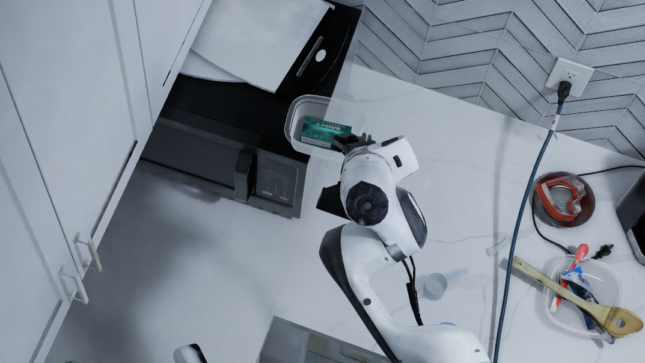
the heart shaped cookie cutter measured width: 10cm
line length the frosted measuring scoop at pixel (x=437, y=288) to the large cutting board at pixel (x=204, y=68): 69cm
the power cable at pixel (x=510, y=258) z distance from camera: 245cm
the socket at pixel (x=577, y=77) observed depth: 243cm
